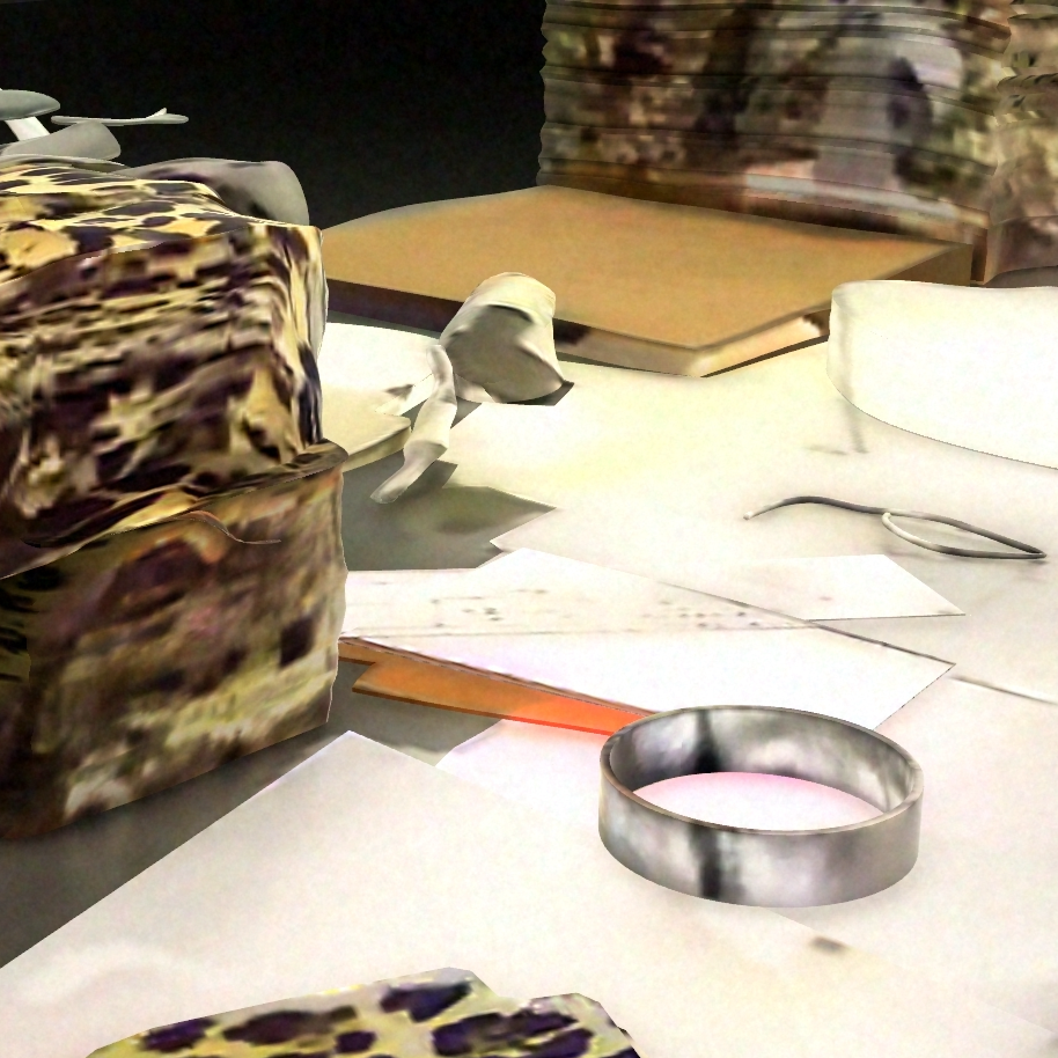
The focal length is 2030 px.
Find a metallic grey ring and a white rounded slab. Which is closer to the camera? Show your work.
Metallic grey ring: pixel (677, 742), depth ≈ 54.7 cm
White rounded slab: pixel (932, 372), depth ≈ 84.6 cm
Depths: 54.7 < 84.6
Closer to the camera: metallic grey ring
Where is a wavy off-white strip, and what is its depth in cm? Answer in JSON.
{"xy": [425, 434], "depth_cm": 82.6}
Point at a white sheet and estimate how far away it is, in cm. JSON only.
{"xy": [534, 630], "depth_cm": 63.9}
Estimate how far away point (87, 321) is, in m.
0.47
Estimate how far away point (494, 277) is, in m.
1.02
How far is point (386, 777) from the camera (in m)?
0.55
